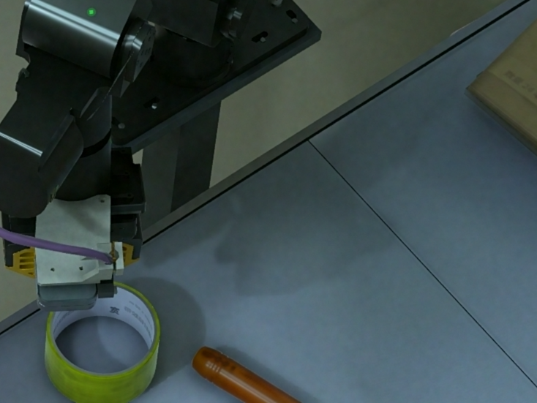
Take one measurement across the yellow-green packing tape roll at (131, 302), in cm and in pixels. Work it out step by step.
True span: about 8.4 cm
Edge pixels: (46, 342), (158, 342)
Span in pixels = 158 - 46 = 112 px
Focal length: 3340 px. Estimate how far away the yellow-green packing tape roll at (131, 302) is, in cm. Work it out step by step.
Distance = focal length * true span / span in pixels = 3340 * 8.4 / 112 = 250.5 cm
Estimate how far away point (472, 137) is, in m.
2.672
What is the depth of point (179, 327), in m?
2.553
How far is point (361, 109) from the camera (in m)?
2.680
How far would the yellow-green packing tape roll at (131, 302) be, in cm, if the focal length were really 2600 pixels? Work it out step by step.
Distance = focal length * true span / span in pixels = 2600 * 8.4 / 112 = 195.0 cm
